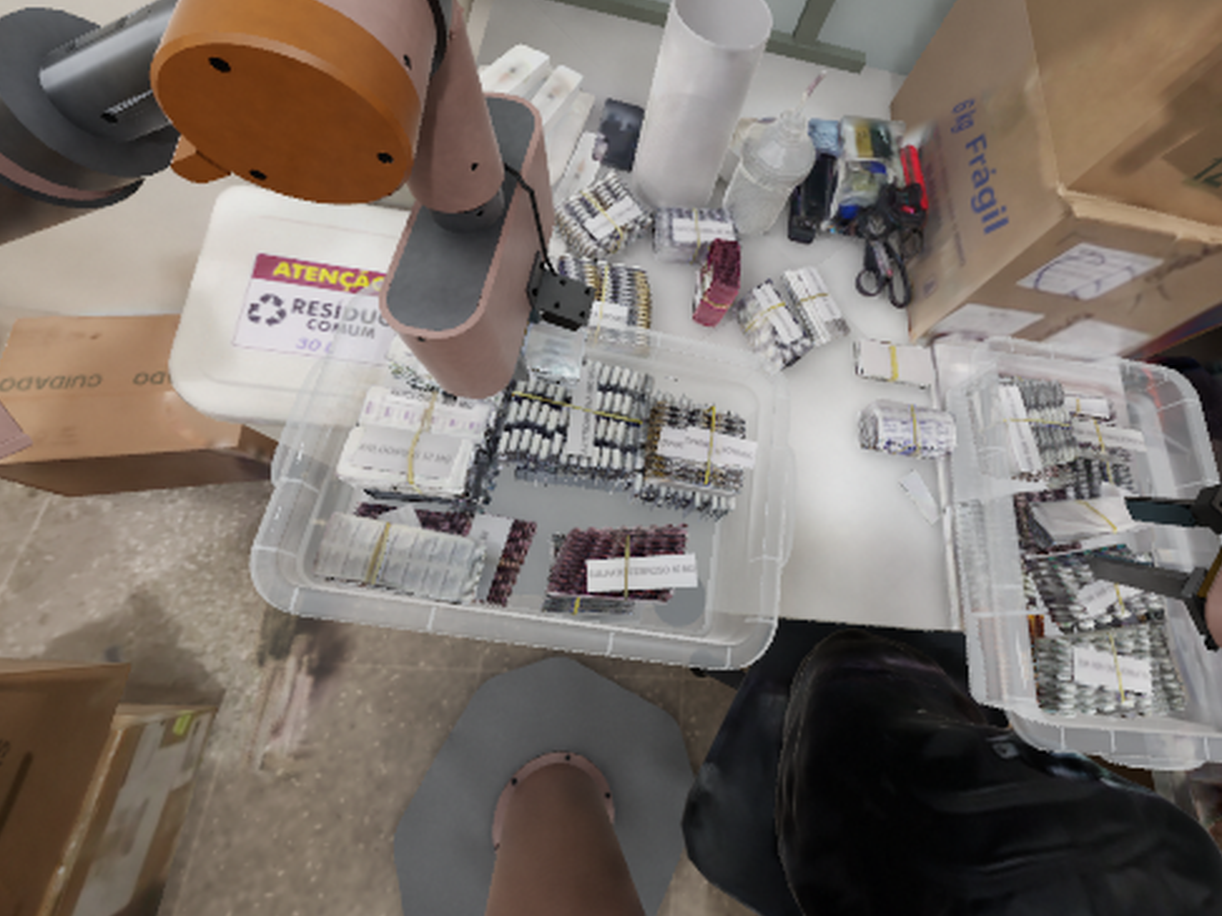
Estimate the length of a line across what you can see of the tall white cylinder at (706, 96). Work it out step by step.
True span ~ 8.8 cm
Opposite edges: (652, 83), (742, 105)
Span in pixels = sqrt((742 - 652)**2 + (105 - 83)**2) = 93 px
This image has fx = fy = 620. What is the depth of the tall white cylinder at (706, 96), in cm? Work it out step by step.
Distance = focal length * true span / span in pixels = 620 * 8.8 / 93 = 58.7 cm
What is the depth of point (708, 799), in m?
0.812
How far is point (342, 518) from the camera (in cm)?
47.1
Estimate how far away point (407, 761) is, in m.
1.113
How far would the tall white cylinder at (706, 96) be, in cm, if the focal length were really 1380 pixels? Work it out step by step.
Distance = focal length * true span / span in pixels = 1380 * 8.8 / 93 = 130.6 cm
